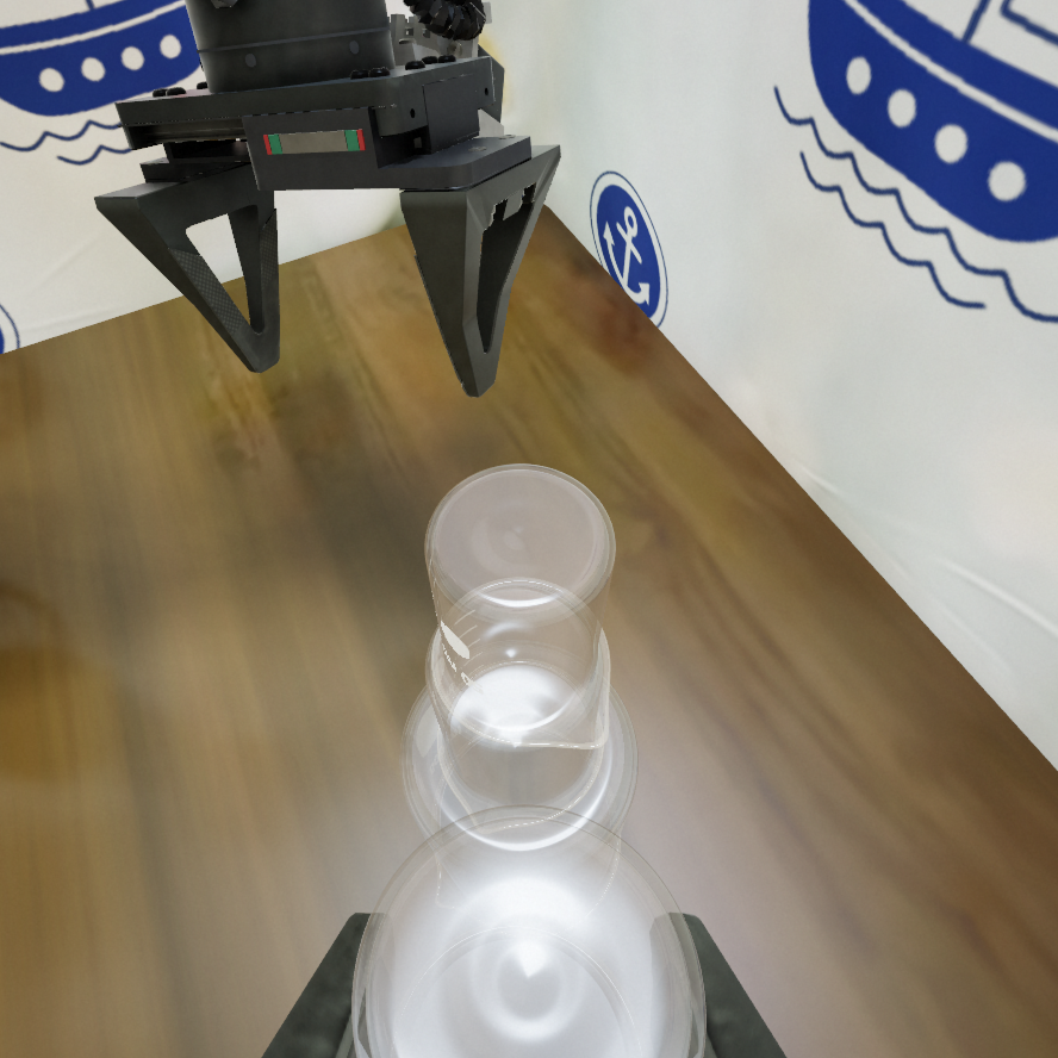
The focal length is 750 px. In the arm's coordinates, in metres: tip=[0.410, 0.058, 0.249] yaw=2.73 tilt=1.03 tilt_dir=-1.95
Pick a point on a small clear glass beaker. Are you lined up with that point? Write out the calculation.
Small clear glass beaker: pixel (502, 590)
Spot straight below the gripper: (539, 1011)
Offset right in the image ≈ -0.005 m
Offset up in the image ≈ 0.063 m
Image right, in the arm's axes = (cos(yaw), sin(yaw)) = (cos(2.73), sin(2.73)) = (-0.916, 0.400)
Image up, in the arm's axes = (-sin(yaw), cos(yaw)) = (-0.400, -0.916)
Move = offset right · image right + offset up · image up = -0.005 · (-0.916, 0.400) + 0.063 · (-0.400, -0.916) = (-0.021, -0.060) m
Target = tip + move = (0.410, 0.058) + (-0.021, -0.060) = (0.389, -0.002) m
Distance to move = √((-0.021)² + (-0.060)²) = 0.064 m
Lined up (within 0.02 m)? 0.064 ≥ 0.02, so no
